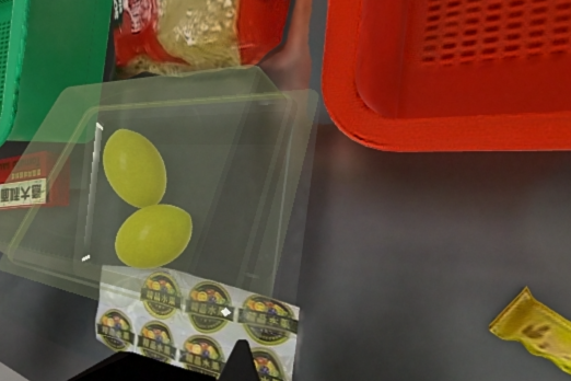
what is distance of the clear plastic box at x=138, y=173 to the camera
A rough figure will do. Roughly 16 centimeters
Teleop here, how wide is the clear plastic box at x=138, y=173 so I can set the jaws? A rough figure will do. Roughly 21 centimeters
